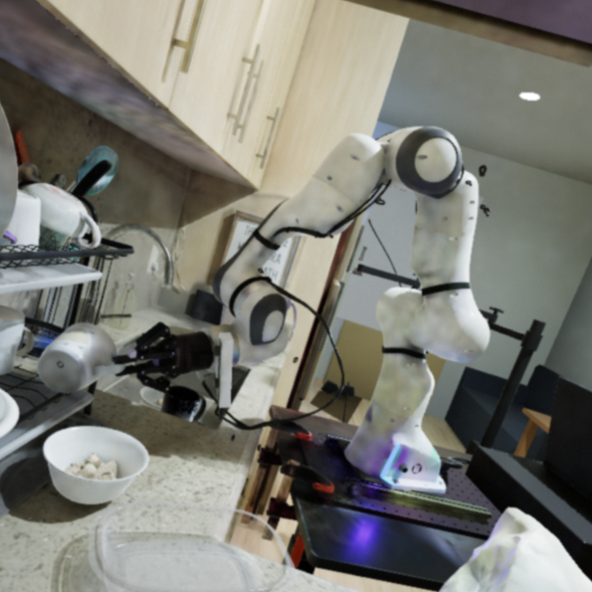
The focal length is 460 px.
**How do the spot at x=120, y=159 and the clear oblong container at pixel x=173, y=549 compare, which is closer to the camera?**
The clear oblong container at pixel x=173, y=549.

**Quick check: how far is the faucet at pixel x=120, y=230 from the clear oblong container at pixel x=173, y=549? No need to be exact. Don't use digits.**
Eighty-four centimetres.

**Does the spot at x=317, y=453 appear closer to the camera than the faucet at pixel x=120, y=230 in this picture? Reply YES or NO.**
YES.

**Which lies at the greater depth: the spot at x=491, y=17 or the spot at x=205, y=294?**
The spot at x=205, y=294.

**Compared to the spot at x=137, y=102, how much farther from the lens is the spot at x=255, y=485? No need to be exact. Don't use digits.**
Twenty-nine centimetres.

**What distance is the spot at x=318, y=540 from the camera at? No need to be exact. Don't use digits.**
Seventy-four centimetres.

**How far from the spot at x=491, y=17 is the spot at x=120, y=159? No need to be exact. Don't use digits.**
One hundred twenty-one centimetres.

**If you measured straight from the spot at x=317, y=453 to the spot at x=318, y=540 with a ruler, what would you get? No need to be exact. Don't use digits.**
Thirty centimetres.

